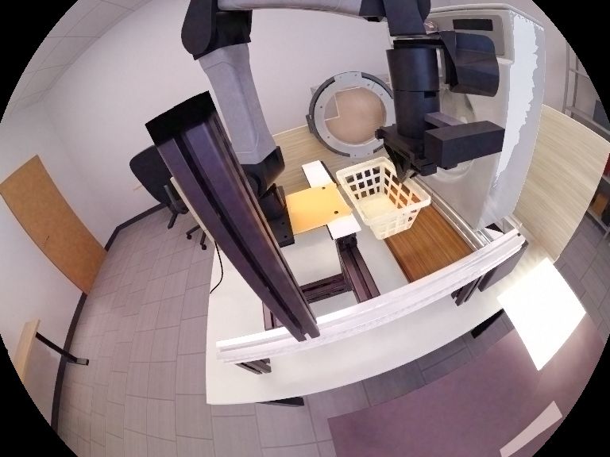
Relative to the camera, the cream plastic basket at 386,211 sits at a depth of 364 mm.
Seen from the camera, the spot at pixel 238,416 lies at a depth of 899 mm.
Of the spot at pixel 244,117 and the spot at pixel 215,155, the one in front from the camera's view is the spot at pixel 215,155.
The distance separating the spot at pixel 215,155 and the cream plastic basket at 386,211 is roughly 309 mm.
The spot at pixel 449,422 sits 254 mm from the camera.
By my estimate, the spot at pixel 464,252 is 398 mm from the camera.
Of the spot at pixel 372,197 and the spot at pixel 198,140, the shallower in depth is the spot at pixel 198,140.
The spot at pixel 238,416 and the spot at pixel 372,197 sit about 1323 mm from each other.
